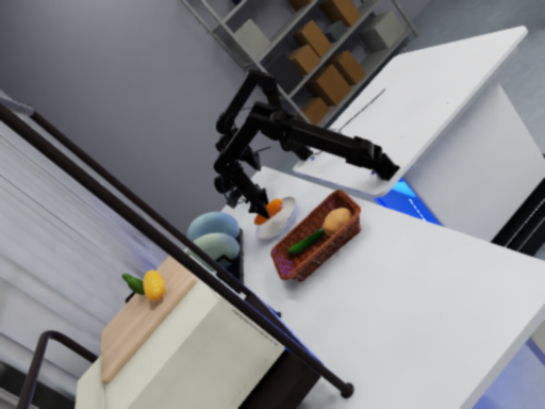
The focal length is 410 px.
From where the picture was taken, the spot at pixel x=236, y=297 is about 0.683 m away.
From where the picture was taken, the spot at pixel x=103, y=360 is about 0.890 m away.
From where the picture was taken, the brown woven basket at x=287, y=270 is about 1.199 m away.
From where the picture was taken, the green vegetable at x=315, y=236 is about 1.223 m away.
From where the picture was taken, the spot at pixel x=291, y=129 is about 1.194 m away.
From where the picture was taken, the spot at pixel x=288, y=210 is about 1.536 m away.
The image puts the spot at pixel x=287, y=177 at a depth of 1.783 m.
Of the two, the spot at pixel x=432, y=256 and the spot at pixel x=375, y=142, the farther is the spot at pixel x=375, y=142.
